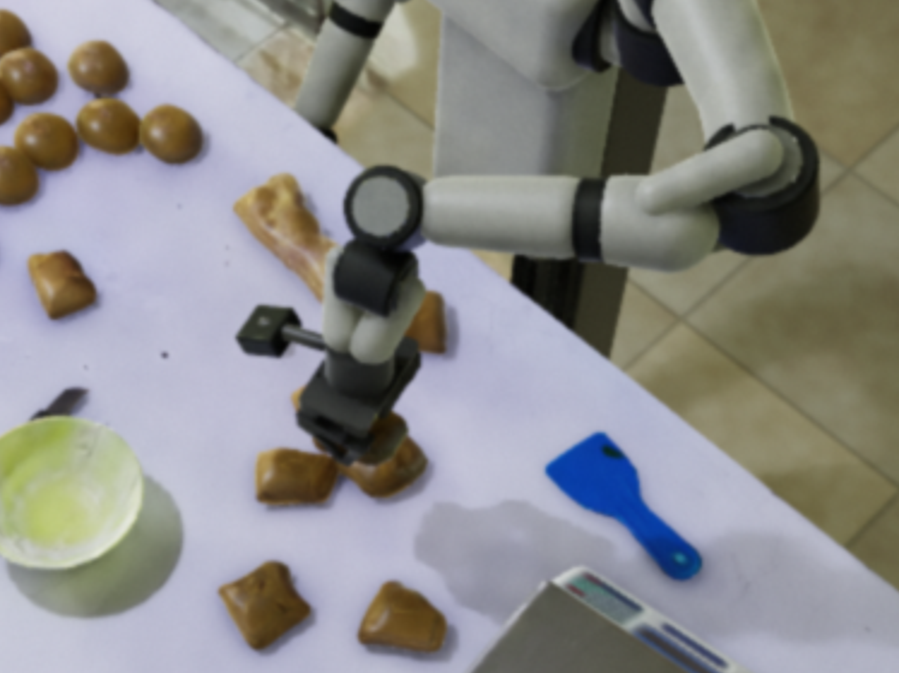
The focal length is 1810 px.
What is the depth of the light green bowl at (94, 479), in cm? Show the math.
Actual size ≈ 14.8 cm
Edge pixels: (55, 416), (55, 569)
Apparent size = 569 − 416 = 153 px
Distance = focal length × actual size ÷ apparent size = 1810 × 14.8 ÷ 153 = 175.1 cm
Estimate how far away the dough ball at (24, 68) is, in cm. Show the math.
Actual size ≈ 6.2 cm
Edge pixels: (12, 50), (45, 100)
Apparent size = √((45 − 12)² + (100 − 50)²) = 60 px
Distance = focal length × actual size ÷ apparent size = 1810 × 6.2 ÷ 60 = 187.0 cm
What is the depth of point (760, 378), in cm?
294.1
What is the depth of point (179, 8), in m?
3.273
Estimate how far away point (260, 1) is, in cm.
329.2
